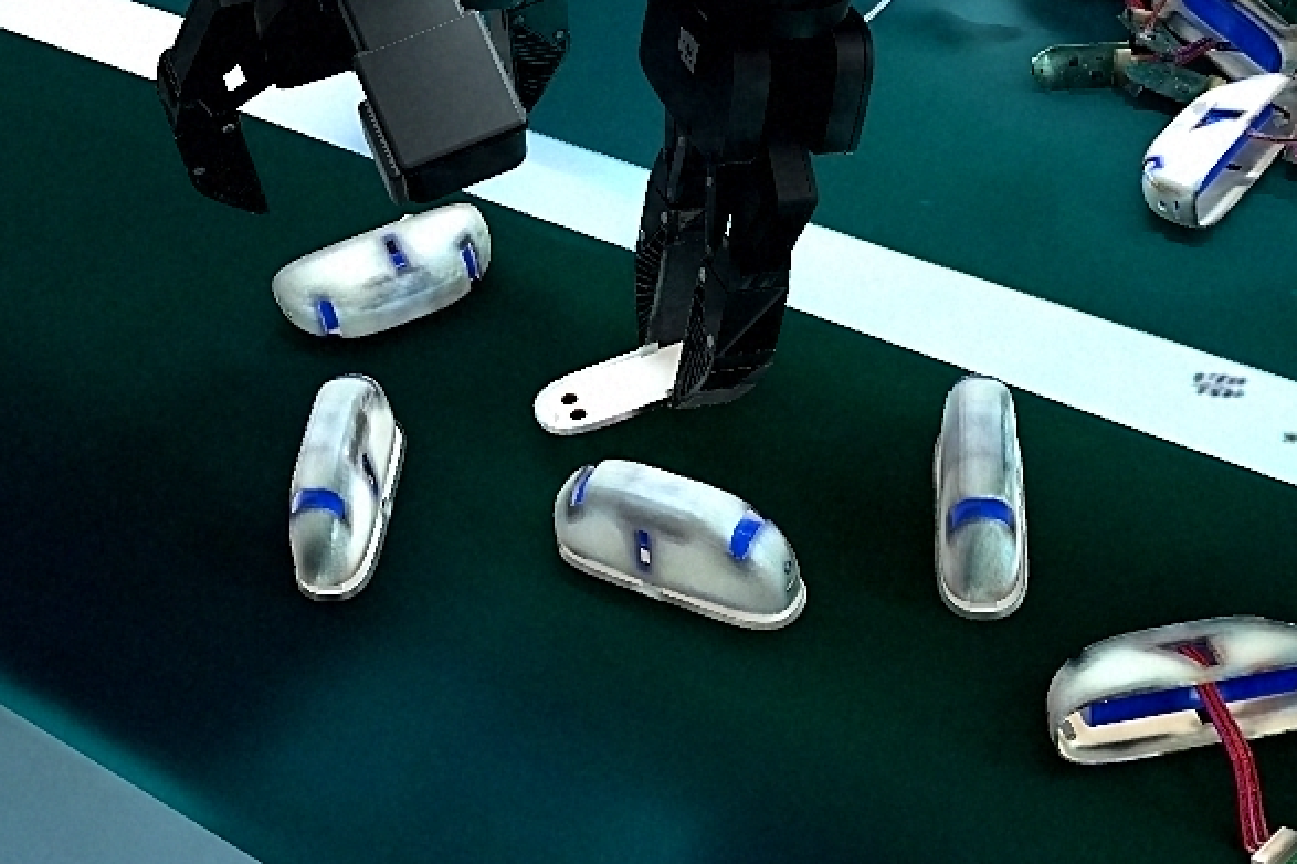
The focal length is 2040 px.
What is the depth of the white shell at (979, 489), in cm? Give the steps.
Actual size ~ 2.8 cm
Edge pixels: (939, 489), (1018, 489)
Size in pixels = 1018 - 939 = 79 px
Depth = focal length * actual size / size in pixels = 2040 * 2.8 / 79 = 72.3 cm
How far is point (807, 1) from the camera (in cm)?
67.5
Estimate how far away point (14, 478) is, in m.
0.85
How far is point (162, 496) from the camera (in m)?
0.83
